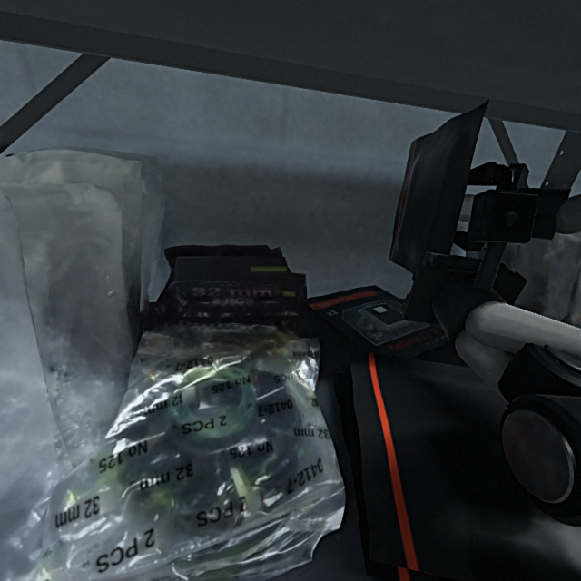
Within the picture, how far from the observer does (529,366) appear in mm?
197

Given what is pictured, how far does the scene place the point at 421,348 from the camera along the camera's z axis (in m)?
0.447

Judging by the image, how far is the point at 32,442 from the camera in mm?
209

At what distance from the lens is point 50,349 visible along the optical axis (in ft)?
0.741

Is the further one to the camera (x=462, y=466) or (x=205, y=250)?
(x=205, y=250)

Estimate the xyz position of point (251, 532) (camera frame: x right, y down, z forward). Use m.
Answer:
(-0.025, 0.154, 0.179)

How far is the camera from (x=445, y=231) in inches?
13.48

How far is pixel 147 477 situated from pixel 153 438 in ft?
0.088

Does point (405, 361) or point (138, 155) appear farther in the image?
point (138, 155)

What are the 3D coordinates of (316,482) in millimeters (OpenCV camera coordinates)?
(18, 135, 197)

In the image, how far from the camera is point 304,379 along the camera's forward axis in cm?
27.6

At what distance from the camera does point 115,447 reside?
20.0 cm

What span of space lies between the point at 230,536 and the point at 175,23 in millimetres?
457

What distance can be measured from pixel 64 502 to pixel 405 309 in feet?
1.040

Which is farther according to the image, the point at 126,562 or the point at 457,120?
the point at 457,120

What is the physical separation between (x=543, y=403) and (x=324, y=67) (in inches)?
17.63

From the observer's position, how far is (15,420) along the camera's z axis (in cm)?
20.2

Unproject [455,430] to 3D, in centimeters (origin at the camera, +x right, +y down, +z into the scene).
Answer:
(14.6, 12.4, 24.8)

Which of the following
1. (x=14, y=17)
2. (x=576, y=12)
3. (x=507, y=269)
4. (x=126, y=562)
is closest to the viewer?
(x=126, y=562)

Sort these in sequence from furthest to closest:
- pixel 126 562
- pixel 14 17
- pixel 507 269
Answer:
pixel 14 17 > pixel 507 269 > pixel 126 562

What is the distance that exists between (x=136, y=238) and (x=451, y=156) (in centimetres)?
37.2

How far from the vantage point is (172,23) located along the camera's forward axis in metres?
0.296

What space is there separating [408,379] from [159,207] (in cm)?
42.7
